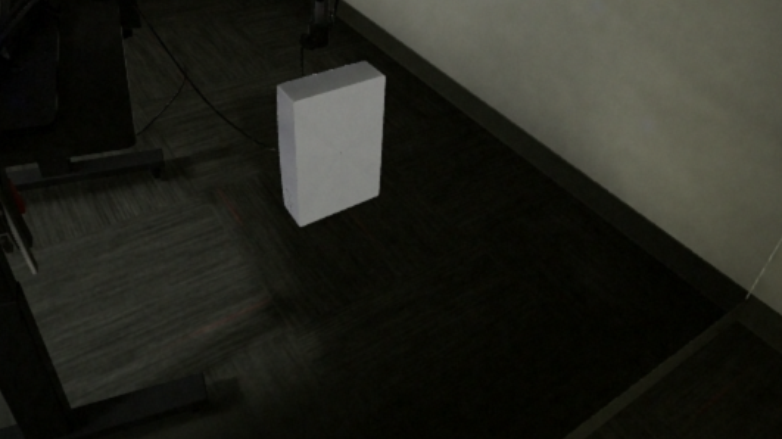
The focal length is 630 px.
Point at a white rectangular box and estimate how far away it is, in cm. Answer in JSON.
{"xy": [317, 111], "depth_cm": 43.9}
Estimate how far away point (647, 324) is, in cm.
171.4
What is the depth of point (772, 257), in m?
1.617
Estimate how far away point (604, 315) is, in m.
1.728
